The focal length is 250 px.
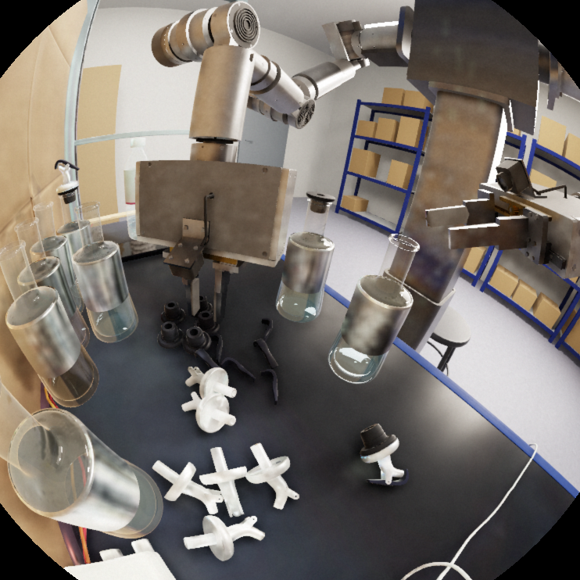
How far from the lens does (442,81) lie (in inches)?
11.09

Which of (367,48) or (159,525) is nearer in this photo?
(159,525)

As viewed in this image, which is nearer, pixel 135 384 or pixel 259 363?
pixel 135 384

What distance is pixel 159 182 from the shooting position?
0.187m

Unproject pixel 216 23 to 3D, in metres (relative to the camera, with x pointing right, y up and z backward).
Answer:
(-0.059, 0.223, -0.110)

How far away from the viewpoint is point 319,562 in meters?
0.094

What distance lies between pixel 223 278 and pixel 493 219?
0.282 m

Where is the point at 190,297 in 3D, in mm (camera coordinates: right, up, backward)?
(-109, -8, -254)

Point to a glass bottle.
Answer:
[107, 263]

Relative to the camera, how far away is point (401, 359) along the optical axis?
0.284 m

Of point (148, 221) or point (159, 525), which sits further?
point (148, 221)

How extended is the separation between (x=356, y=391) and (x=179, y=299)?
0.255m

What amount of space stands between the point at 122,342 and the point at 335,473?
0.852 ft

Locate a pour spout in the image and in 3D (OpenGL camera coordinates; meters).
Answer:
(218, 377), at (-0.063, -0.078, -0.201)

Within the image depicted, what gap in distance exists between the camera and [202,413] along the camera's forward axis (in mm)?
164

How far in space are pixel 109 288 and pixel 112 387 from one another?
3.92 inches

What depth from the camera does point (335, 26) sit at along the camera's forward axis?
0.368m

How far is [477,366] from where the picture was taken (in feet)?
4.321

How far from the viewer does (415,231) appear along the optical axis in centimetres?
45.7
